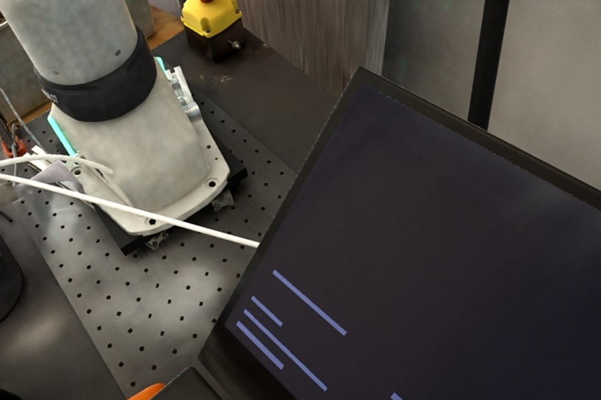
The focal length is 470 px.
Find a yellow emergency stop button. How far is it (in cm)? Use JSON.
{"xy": [209, 24], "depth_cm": 70.3}
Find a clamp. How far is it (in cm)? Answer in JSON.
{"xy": [5, 135], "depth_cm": 67.7}
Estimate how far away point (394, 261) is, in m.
0.262
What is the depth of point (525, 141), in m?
0.917
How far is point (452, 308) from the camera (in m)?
0.245
